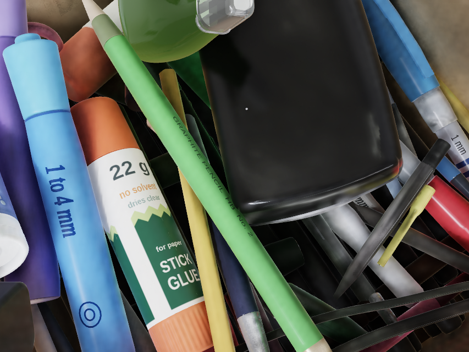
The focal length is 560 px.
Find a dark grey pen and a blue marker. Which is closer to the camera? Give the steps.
Dark grey pen: at (419, 180), depth ≈ 20.8 cm
Blue marker: at (71, 184), depth ≈ 18.3 cm
Compare the depths: 18.3 < 20.8
Closer: blue marker
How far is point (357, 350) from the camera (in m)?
0.176
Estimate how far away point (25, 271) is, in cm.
17.9
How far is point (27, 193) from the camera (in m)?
0.186
